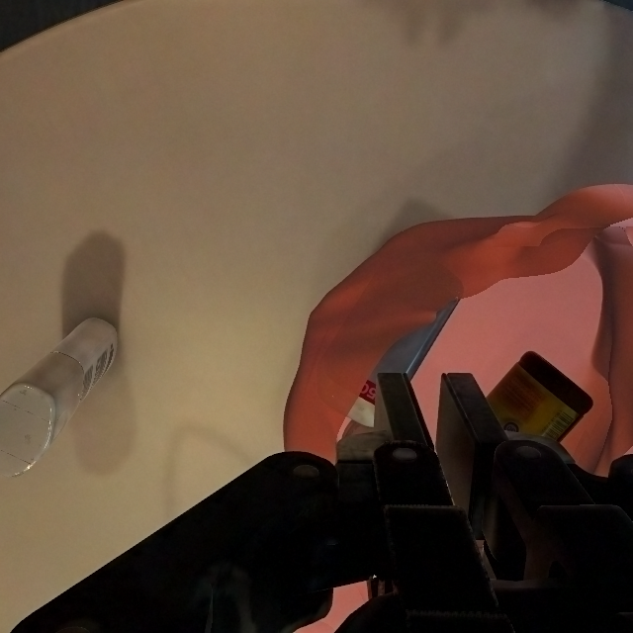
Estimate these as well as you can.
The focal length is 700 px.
measured distance point x=478, y=415 to the white cylindrical container seen at x=98, y=339 ... 11 in
which nearer the white cylindrical container seen at x=98, y=339 vs point x=55, y=552 ... The white cylindrical container seen at x=98, y=339
depth of point x=366, y=222 ... 16 in
estimated depth of point x=403, y=194 ... 16 in
closest between point x=92, y=61 and point x=478, y=415 ... Point x=478, y=415
point x=7, y=77 depth (from camera) ... 15 in
